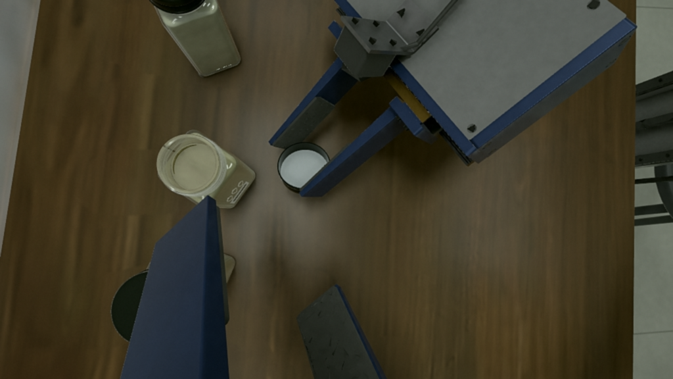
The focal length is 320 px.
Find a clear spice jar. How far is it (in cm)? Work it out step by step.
Pixel: (209, 27)
Endpoints: (177, 44), (227, 23)
Size in the image = √((227 − 177)² + (44 − 23)²) = 54 px
Actual size ≈ 3.9 cm
Depth = focal length × actual size / size in the image = 320 × 3.9 / 54 = 23.1 cm
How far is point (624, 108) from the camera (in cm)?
33.8
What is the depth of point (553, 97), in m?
0.156
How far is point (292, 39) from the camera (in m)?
0.304
